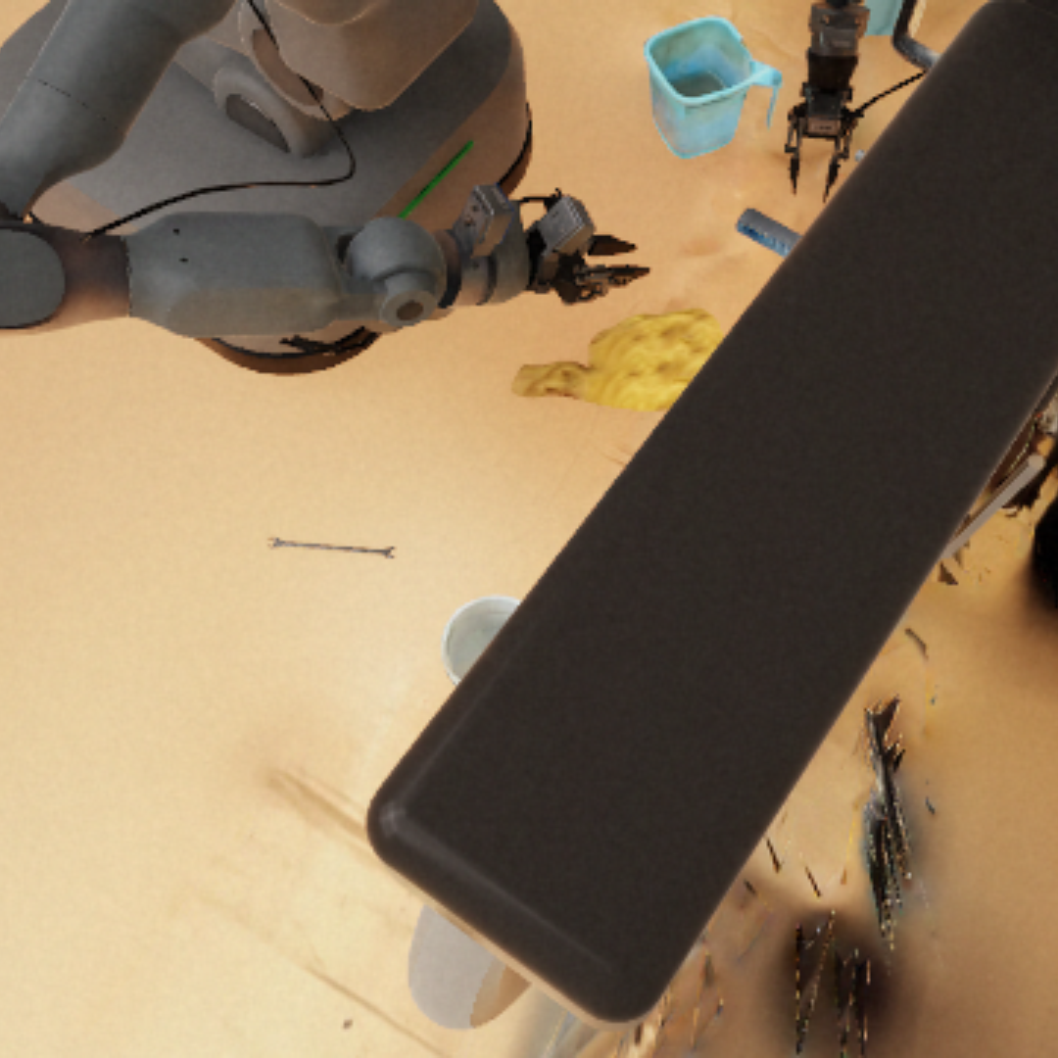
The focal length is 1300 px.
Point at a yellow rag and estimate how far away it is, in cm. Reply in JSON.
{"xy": [659, 357], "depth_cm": 173.8}
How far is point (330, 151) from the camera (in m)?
1.577
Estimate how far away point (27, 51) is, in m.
1.657
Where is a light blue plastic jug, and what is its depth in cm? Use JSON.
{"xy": [715, 80], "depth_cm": 190.0}
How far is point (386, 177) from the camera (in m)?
1.577
